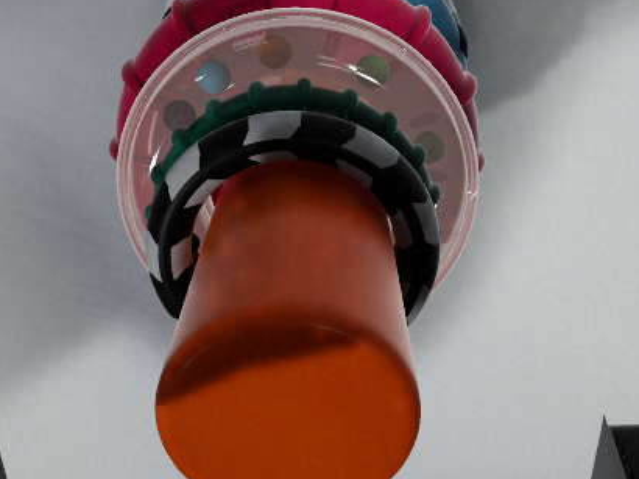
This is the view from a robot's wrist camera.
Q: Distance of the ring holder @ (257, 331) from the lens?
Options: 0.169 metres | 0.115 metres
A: 0.115 metres
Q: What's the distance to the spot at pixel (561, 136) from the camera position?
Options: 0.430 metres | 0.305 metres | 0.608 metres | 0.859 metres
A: 0.305 metres
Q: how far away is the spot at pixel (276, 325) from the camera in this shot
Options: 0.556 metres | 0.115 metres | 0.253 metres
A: 0.115 metres
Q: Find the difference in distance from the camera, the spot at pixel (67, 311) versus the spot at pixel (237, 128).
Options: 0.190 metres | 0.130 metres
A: 0.190 metres
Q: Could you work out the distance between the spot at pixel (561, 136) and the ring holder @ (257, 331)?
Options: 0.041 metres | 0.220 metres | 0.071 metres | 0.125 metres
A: 0.220 metres
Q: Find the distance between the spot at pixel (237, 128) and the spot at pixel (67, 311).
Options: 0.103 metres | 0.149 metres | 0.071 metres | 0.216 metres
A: 0.216 metres
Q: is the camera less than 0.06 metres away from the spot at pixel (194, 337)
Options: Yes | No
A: No
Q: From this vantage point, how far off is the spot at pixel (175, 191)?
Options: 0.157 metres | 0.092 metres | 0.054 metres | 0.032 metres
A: 0.157 metres
